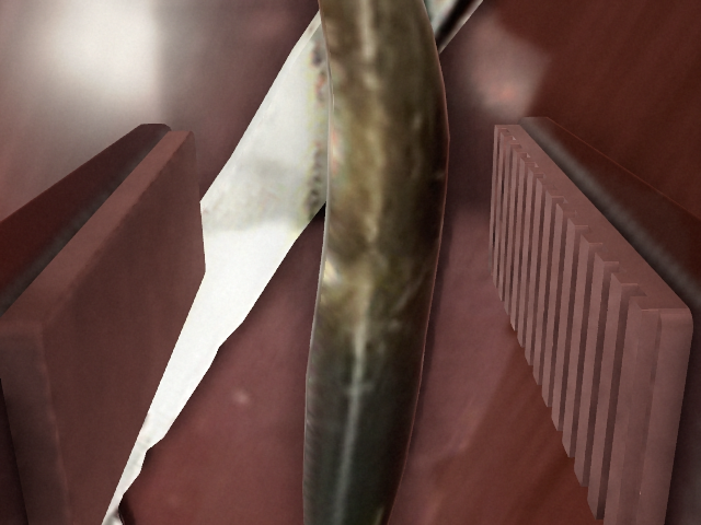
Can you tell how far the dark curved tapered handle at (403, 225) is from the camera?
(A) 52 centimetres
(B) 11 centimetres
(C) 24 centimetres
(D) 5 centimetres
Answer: (B)
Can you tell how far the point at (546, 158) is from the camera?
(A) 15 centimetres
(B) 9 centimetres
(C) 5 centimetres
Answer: (B)
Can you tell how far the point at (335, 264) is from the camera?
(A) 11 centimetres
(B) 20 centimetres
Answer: (A)
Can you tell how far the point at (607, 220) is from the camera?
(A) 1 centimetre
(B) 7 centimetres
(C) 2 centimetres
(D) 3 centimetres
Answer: (B)
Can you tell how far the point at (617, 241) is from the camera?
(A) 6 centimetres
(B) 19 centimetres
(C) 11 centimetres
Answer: (A)
